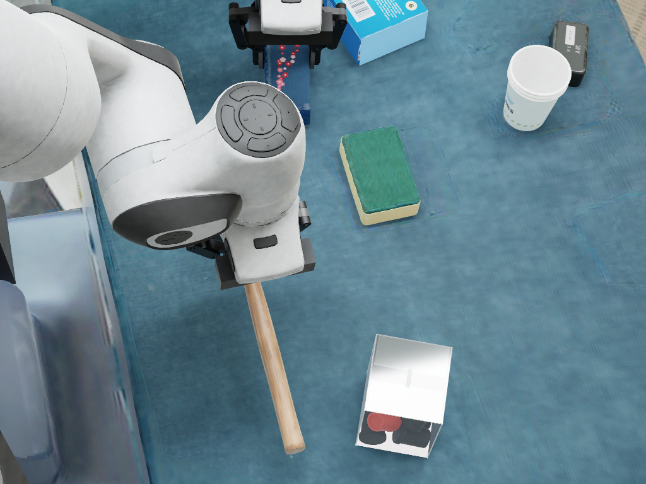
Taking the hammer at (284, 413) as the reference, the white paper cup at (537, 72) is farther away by 0.24 m.
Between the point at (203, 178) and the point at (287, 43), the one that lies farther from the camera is the point at (287, 43).
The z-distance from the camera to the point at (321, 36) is 1.35 m.
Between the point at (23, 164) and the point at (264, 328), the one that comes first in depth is the point at (23, 164).
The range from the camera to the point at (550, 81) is 1.51 m.
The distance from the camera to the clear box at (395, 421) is 1.25 m.
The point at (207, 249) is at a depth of 1.26 m.
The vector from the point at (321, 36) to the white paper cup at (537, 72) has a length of 0.30 m.
